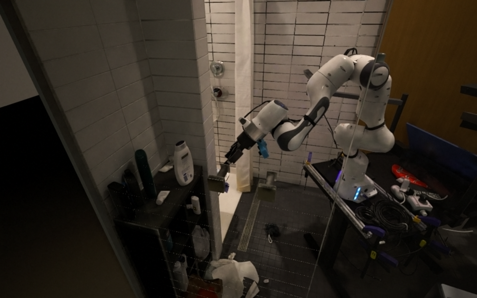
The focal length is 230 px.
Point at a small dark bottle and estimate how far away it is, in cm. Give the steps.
Pixel: (139, 201)
Edge pixels: (126, 169), (140, 206)
Size in pixels = √((140 - 126)² + (206 - 169)²) = 40 px
Physical size ≈ 17.5 cm
Depth = focal length · physical size / size in pixels = 230 · 17.5 / 40 = 100.6 cm
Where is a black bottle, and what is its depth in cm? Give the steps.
Pixel: (115, 186)
Edge pixels: (114, 181), (129, 217)
Size in pixels = √((129 - 114)² + (217 - 181)²) = 39 px
Physical size ≈ 15.9 cm
Depth = focal length · physical size / size in pixels = 230 · 15.9 / 39 = 93.8 cm
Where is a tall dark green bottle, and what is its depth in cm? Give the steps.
Pixel: (140, 163)
Edge pixels: (138, 149), (151, 194)
Size in pixels = √((151 - 138)² + (194 - 149)²) = 47 px
Physical size ≈ 21.1 cm
Depth = focal length · physical size / size in pixels = 230 · 21.1 / 47 = 103.3 cm
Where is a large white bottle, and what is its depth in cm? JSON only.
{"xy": [185, 165], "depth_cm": 110.7}
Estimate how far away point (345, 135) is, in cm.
108.4
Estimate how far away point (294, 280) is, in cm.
166.8
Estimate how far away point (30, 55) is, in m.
0.612
